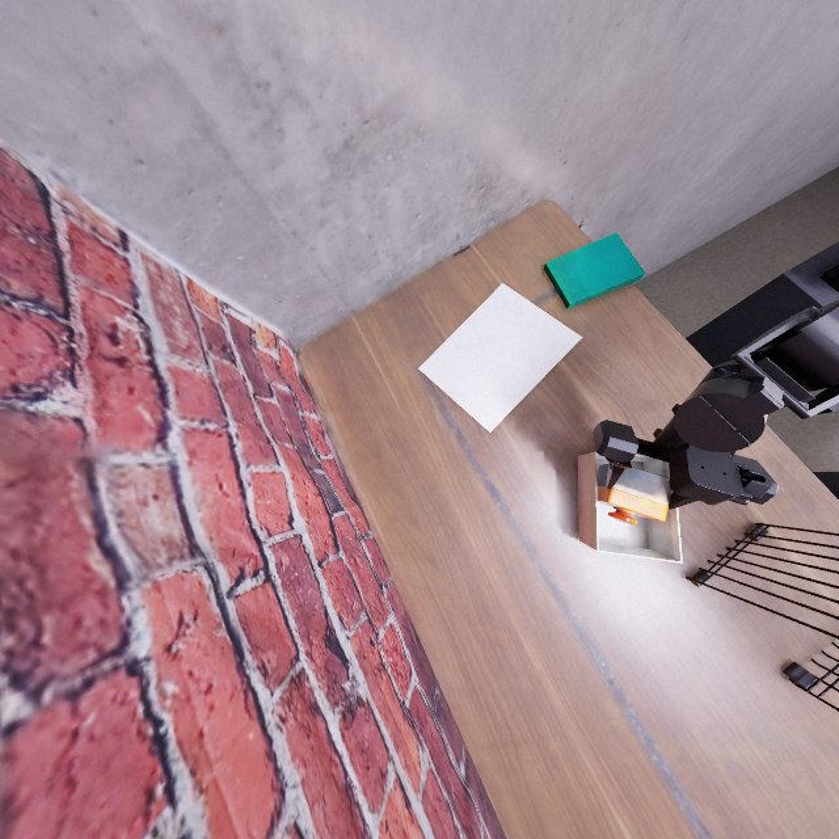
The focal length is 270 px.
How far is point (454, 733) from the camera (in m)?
0.469
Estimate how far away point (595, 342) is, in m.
0.573
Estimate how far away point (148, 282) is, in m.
0.364
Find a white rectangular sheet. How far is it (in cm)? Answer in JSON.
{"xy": [514, 328], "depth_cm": 60.9}
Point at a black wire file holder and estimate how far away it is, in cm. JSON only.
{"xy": [758, 532], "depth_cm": 44.5}
